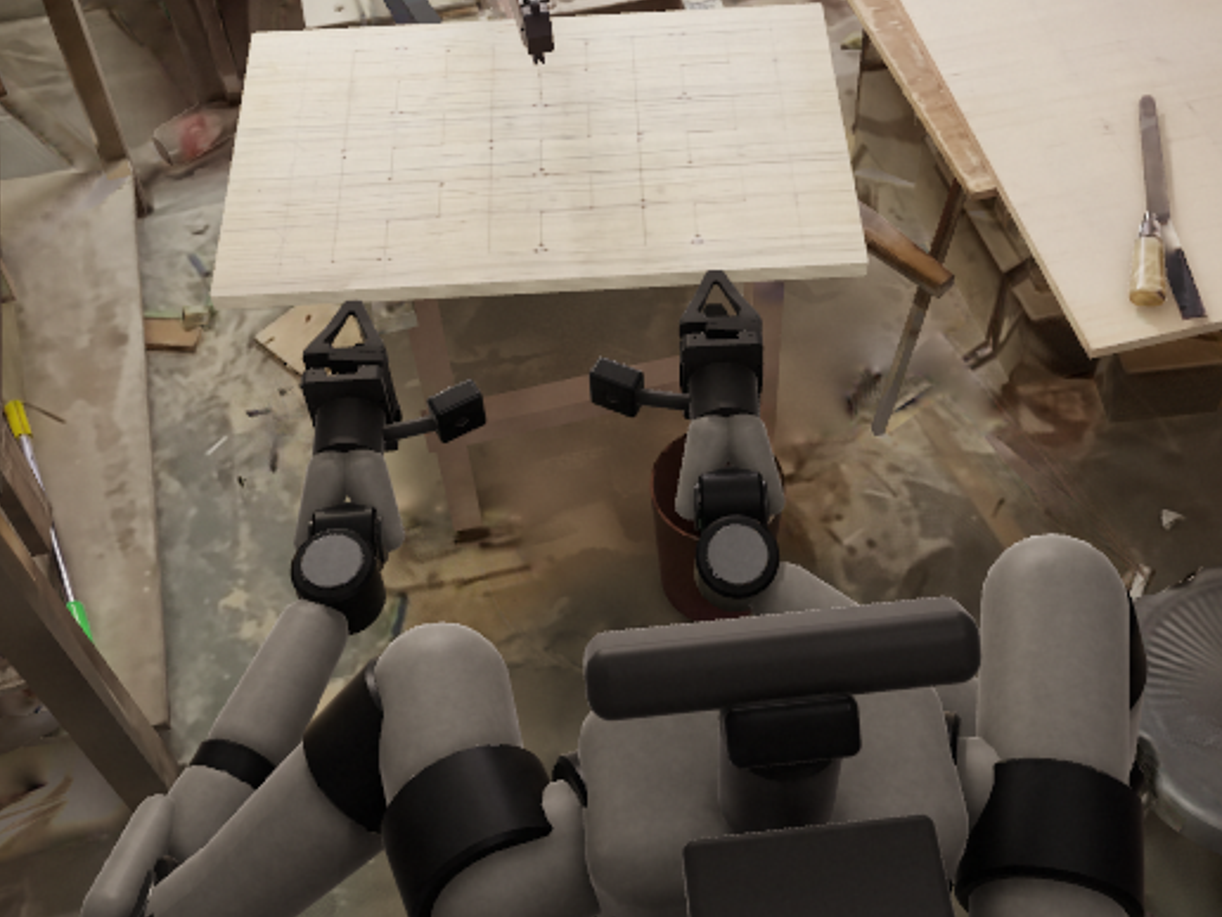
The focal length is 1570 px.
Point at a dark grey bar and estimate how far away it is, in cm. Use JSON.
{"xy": [408, 3], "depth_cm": 178.7}
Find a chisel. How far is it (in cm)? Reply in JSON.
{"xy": [1166, 261], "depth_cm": 150.2}
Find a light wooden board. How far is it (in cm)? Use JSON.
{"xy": [768, 169], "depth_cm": 144.2}
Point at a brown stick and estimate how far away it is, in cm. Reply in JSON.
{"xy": [884, 249], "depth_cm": 162.4}
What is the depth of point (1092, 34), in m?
1.722
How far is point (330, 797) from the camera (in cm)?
88.9
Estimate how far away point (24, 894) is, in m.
1.879
